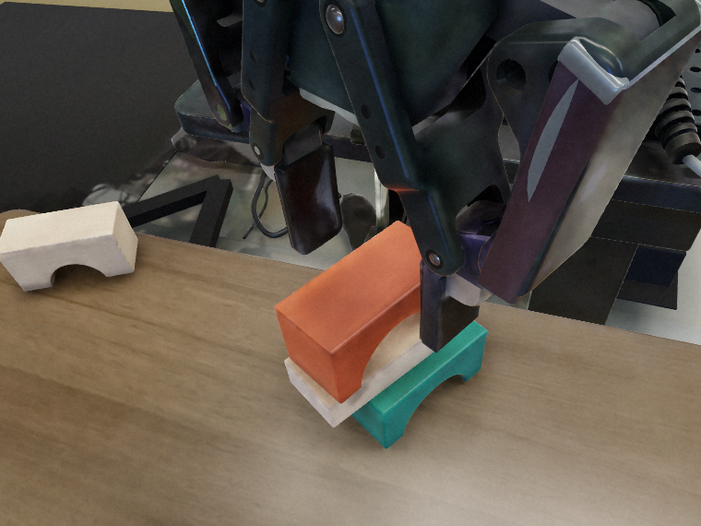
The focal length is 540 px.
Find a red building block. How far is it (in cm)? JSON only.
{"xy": [345, 327], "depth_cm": 17.3}
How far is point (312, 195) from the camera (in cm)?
19.0
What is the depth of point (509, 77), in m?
0.09
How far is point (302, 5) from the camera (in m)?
0.12
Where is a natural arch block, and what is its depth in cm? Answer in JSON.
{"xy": [36, 251], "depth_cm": 28.3}
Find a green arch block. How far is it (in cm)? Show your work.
Pixel: (462, 352)
Edges: (369, 431), (485, 338)
Span in pixels = sqrt((485 - 369)**2 + (431 - 338)**2) = 149 px
Actual span ~ 6.3 cm
Depth = focal length * actual span / span in pixels = 540 * 6.3 / 149 = 22.8 cm
